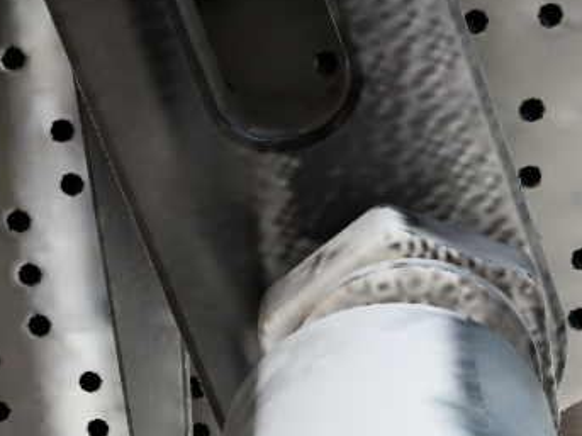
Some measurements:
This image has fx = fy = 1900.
Q1. Any idea how far the spot at (x=102, y=184) is from the spot at (x=484, y=250), in mm?
A1. 42 mm.

Q2. please estimate depth for the spot at (x=484, y=250)
Measure in mm.
A2. 144 mm.

Q3. Between the spot at (x=352, y=189) and the spot at (x=367, y=99), what's the distance, in mm?
A3. 7 mm.

Q4. How far off is the spot at (x=102, y=184) from whoever took this picture, in mm?
A4. 172 mm.

Q5. Please determine how far apart the spot at (x=284, y=245) and the spot at (x=19, y=380) are. Measure in mm.
A5. 45 mm.

Q6. Looking at this photo, what's the depth of the spot at (x=284, y=245), in mm?
A6. 150 mm.

